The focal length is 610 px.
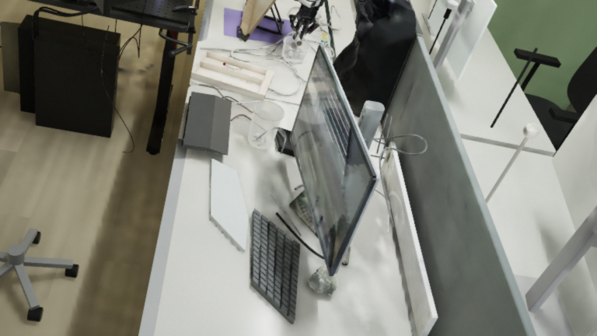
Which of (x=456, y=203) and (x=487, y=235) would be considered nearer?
(x=487, y=235)

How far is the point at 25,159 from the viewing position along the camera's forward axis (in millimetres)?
2792

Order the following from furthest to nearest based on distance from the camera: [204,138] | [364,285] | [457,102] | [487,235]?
[457,102], [204,138], [364,285], [487,235]

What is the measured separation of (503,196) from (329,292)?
0.93 meters

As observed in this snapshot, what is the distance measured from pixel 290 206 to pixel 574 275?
0.98m

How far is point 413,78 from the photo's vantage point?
2.15 meters

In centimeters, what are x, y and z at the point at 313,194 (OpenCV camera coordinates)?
(4.4, 7.8, 178.5)

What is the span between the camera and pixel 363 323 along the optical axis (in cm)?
165.9

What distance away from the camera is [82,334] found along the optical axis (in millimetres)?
2216

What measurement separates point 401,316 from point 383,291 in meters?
0.09

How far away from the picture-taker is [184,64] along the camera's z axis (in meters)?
3.72

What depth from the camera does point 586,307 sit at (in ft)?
6.35

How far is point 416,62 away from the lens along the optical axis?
2.15 meters

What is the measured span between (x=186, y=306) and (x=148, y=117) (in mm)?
1872

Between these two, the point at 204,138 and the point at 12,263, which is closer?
the point at 204,138

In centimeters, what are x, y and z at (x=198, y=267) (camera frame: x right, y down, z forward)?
(-27.0, 27.0, 165.8)

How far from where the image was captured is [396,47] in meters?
2.23
